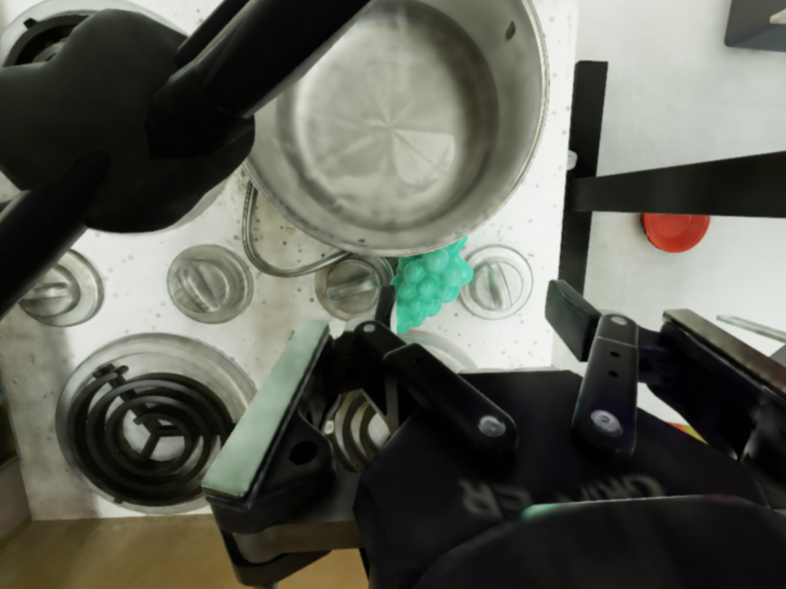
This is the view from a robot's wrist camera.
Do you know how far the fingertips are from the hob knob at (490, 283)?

Approximately 4.5 cm

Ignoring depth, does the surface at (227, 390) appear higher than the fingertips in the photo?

No

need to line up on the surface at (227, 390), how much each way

Left: 15.6 cm and down: 8.5 cm

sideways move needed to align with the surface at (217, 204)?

Left: 15.4 cm

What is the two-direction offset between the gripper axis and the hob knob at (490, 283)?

Right: 2.2 cm and down: 1.4 cm

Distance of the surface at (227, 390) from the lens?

Approximately 21.6 cm

